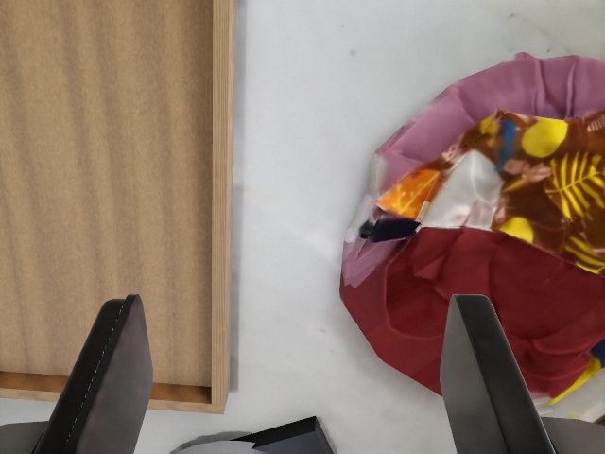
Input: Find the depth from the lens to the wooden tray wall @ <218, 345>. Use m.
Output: 0.377
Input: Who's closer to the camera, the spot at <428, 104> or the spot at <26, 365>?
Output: spot at <428, 104>
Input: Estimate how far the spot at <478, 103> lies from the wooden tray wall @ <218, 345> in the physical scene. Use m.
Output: 0.207
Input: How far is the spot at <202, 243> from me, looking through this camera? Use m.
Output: 0.368
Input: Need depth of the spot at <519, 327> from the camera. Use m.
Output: 0.378
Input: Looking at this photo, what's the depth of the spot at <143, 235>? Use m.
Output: 0.368
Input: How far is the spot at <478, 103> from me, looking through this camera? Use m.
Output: 0.332
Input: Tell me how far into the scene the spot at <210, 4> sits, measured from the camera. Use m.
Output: 0.315
